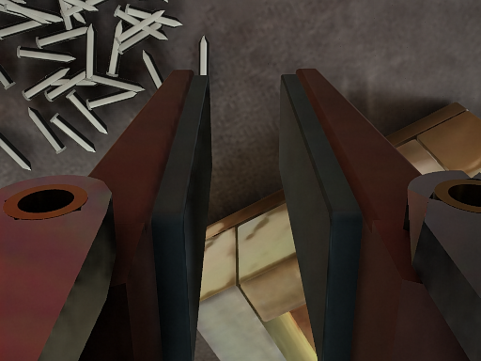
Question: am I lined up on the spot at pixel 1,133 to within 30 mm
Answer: No

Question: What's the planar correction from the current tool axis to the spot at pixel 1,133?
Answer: Left by 65 mm; down by 14 mm

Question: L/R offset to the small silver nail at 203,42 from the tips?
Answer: Left by 10 mm

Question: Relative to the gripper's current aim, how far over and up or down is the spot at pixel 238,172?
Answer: Left by 1 mm; down by 27 mm

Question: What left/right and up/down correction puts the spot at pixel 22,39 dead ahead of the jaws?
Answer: Left by 56 mm; up by 10 mm

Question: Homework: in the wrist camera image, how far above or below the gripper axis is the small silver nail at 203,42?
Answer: Up by 10 mm

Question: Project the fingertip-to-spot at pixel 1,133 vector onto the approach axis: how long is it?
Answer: 37 mm

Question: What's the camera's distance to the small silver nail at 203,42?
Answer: 137 mm

